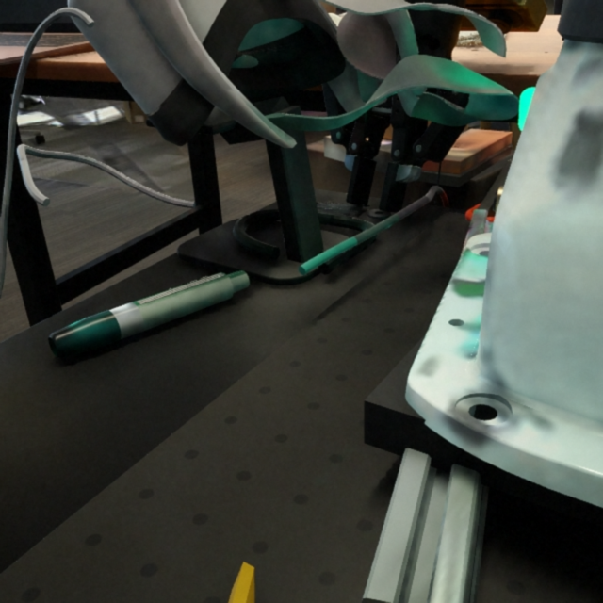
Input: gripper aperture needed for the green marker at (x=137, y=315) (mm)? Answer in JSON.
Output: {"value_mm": 17}
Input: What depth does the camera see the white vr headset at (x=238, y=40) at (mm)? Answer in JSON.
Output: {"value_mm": 365}
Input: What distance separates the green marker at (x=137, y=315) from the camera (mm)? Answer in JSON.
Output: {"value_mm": 370}
